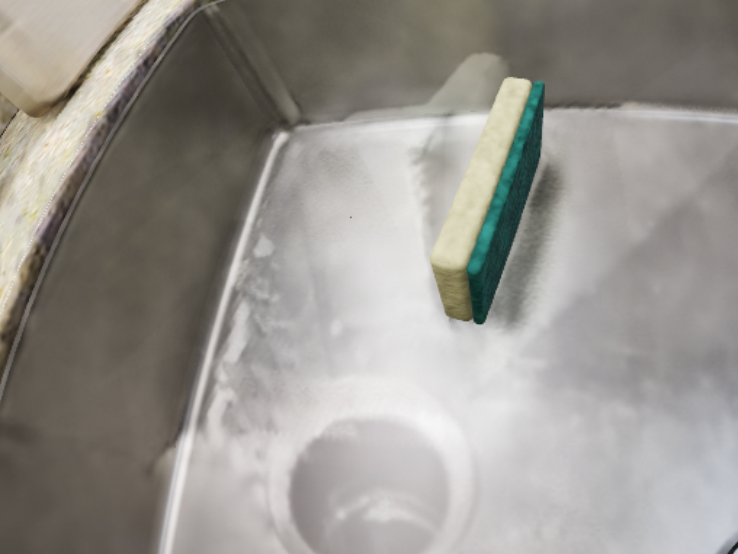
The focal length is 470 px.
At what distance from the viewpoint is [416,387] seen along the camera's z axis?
0.772 ft

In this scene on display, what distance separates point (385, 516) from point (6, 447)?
6.98 inches

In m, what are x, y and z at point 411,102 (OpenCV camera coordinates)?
(0.029, -0.121, 0.310)

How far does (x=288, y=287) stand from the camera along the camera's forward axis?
28.6cm

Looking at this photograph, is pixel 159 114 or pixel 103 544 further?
pixel 159 114

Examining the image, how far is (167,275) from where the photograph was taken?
253mm

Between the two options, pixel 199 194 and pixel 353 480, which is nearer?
pixel 353 480

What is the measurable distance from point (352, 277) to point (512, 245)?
3.71 inches

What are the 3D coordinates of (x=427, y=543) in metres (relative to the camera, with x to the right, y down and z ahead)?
(0.027, 0.126, 0.196)

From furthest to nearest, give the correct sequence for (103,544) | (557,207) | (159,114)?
(557,207) → (159,114) → (103,544)

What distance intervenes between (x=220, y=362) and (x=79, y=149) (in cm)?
14.8

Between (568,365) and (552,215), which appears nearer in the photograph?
(568,365)

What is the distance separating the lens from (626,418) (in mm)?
195

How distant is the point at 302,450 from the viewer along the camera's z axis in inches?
9.25

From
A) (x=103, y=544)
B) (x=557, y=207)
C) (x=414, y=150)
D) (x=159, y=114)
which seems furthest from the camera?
(x=414, y=150)

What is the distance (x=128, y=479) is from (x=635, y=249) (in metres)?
0.304

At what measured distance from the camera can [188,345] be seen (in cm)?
26.9

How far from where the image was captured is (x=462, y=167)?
0.291m

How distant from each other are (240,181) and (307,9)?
5.02 inches

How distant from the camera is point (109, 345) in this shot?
210 mm

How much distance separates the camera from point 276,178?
335 millimetres

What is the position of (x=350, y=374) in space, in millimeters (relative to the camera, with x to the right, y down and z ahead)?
(-10, 52, 248)
